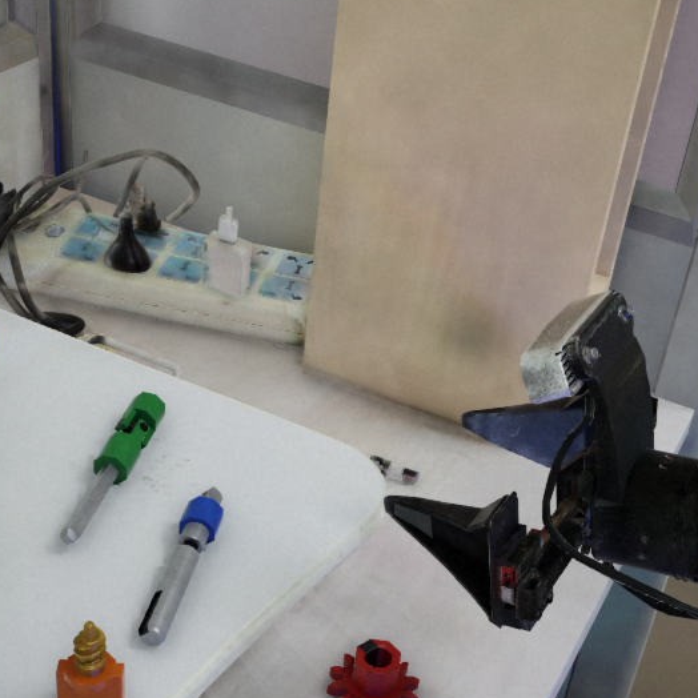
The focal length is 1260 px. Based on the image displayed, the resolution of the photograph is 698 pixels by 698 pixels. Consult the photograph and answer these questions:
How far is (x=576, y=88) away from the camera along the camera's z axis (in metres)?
0.750

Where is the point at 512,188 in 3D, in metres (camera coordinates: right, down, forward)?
(0.103, -0.102, 0.797)

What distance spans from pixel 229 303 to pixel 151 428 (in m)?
0.219

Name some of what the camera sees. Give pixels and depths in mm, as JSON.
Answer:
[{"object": "red gear", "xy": [358, 690], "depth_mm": 672}, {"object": "shaft", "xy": [191, 542], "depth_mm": 668}, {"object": "white charger", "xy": [227, 272], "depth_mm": 947}, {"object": "orange block", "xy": [83, 686], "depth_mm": 563}, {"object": "black plug", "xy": [128, 255], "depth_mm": 964}]

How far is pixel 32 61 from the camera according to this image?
1.064 meters

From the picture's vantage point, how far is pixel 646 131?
2.771ft

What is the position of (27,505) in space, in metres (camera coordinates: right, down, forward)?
(-0.179, 0.087, 0.701)

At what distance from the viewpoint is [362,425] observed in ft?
2.929

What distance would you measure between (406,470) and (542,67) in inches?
10.85

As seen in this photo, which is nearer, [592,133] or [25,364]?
[592,133]

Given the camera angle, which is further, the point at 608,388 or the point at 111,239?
the point at 111,239

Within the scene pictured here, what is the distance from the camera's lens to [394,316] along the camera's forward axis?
879 millimetres

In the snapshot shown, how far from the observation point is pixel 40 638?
0.621 meters

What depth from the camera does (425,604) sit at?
2.458ft

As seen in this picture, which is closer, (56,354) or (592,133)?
(592,133)

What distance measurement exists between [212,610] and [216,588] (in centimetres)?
1.7

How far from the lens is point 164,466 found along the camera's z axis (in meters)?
0.741

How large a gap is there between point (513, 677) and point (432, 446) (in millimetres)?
212
